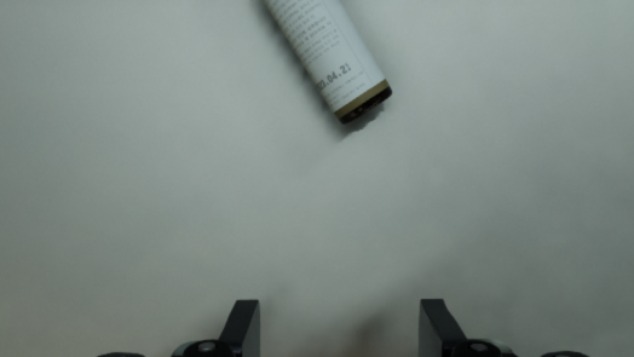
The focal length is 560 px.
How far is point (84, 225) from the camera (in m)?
0.242
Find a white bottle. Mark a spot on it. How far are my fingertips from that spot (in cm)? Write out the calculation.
Where the fingertips would meet: pixel (340, 327), depth ≈ 18.7 cm
White bottle: pixel (313, 26), depth ≈ 20.2 cm
Ahead = object depth − fingertip depth = 20.2 − 18.7 = 1.5 cm
Right of the fingertips ≈ -0.9 cm
Down from the fingertips ≈ -10.6 cm
Straight-line distance = √(ahead² + right² + down²) = √(1.5² + (-0.9)² + (-10.6)²) = 10.7 cm
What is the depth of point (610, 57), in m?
0.227
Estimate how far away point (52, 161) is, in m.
0.236
